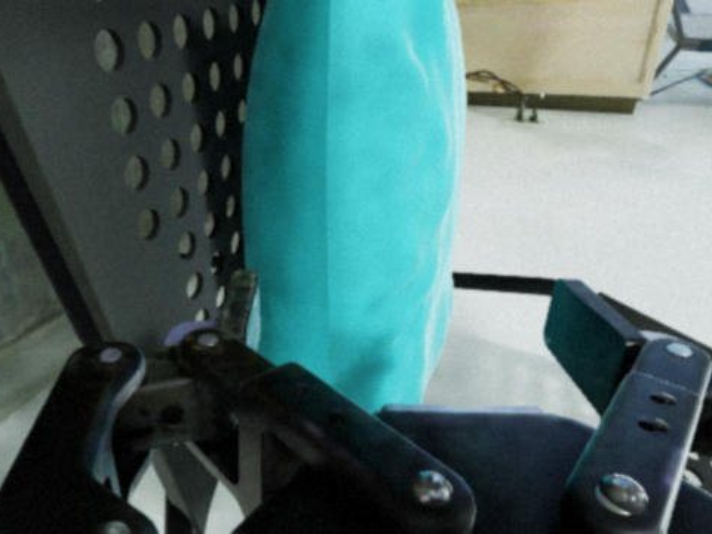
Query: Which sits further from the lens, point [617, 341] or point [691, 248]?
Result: point [691, 248]
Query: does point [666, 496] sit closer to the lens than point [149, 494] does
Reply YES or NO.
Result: YES
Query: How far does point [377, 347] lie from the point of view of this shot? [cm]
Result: 22.3 cm
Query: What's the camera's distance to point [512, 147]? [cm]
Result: 140.7 cm
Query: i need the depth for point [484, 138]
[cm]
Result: 148.8 cm
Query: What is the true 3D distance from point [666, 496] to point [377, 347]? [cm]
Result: 15.2 cm
